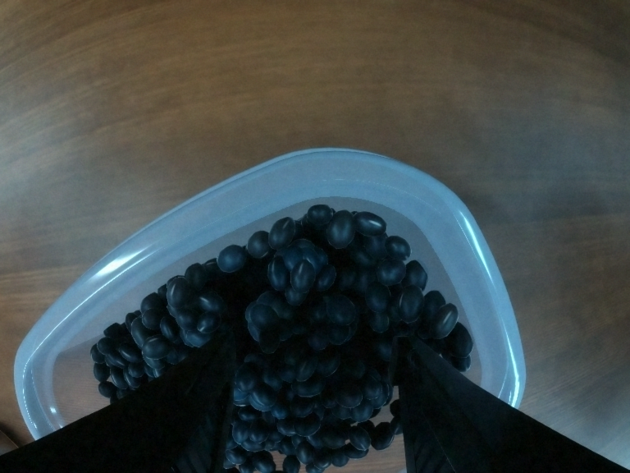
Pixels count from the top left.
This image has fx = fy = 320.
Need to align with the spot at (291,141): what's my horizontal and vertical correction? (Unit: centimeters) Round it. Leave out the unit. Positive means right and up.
[-1, +5]
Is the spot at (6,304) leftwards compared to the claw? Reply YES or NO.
YES.
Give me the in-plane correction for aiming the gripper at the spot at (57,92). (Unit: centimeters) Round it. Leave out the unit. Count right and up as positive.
[-14, +9]
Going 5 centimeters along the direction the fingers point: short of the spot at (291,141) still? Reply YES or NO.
YES.
